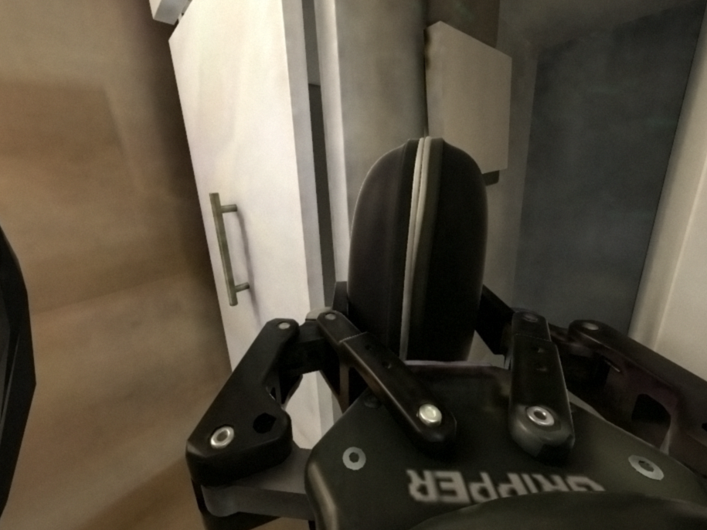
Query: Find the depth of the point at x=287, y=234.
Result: It's 0.242 m away.
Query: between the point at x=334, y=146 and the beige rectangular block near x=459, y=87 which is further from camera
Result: That would be the beige rectangular block near x=459, y=87.
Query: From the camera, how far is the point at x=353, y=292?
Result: Its depth is about 0.132 m.
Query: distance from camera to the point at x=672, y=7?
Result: Maybe 0.360 m.
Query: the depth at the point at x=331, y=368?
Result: Its depth is about 0.119 m.
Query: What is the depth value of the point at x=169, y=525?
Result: The camera is 0.581 m from the point at x=169, y=525.
